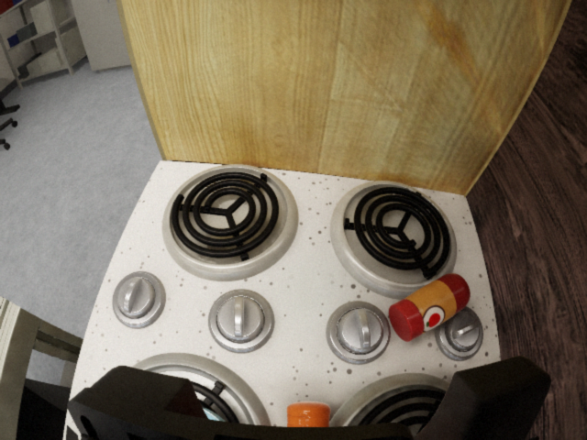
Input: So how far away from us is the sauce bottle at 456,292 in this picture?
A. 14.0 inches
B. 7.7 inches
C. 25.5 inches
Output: B.
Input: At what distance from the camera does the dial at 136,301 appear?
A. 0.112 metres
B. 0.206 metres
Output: B.
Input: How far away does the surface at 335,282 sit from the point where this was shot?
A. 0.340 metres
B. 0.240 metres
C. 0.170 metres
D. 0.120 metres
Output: B.
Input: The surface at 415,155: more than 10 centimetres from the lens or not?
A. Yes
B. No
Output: A.
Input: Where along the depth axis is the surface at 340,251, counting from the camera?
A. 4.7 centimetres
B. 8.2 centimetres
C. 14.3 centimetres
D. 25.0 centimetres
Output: D.
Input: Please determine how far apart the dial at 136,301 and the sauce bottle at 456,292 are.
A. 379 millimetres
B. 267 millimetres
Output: B.
